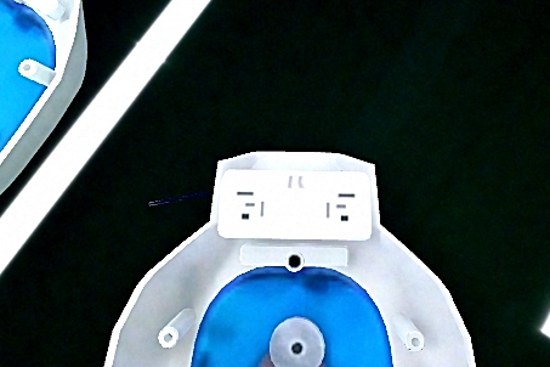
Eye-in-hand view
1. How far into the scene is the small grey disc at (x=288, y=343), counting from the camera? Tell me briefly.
About 9.9 cm from the camera.
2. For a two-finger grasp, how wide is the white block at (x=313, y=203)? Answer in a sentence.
It measures about 1.8 cm.
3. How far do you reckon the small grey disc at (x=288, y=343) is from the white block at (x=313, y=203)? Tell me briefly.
Best guess: 4.2 cm.
